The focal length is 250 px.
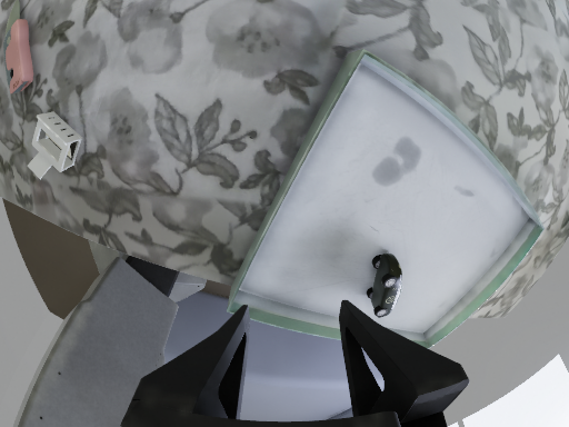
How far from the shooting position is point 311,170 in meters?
0.176

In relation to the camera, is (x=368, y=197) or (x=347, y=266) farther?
(x=347, y=266)

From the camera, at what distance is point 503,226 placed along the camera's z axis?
0.670 feet

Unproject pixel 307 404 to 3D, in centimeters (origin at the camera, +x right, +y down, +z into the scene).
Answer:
(13.7, 114.8, 117.3)

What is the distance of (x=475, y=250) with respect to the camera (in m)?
0.220

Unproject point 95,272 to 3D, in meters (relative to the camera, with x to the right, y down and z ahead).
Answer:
(-1.281, 0.402, 1.291)

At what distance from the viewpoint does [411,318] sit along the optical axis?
277 mm

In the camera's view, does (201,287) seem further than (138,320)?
Yes

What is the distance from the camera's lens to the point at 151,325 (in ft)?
1.214

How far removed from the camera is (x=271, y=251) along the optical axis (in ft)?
0.702

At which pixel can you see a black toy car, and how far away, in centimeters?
(391, 267), 19.2 centimeters

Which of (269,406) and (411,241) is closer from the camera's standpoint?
(411,241)

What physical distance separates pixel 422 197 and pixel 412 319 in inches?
7.46

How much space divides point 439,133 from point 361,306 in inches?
7.75

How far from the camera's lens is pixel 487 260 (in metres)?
0.231

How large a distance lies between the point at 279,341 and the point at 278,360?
0.376 ft

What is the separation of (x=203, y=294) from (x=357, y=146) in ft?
4.315

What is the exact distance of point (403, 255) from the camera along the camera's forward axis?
0.218 m
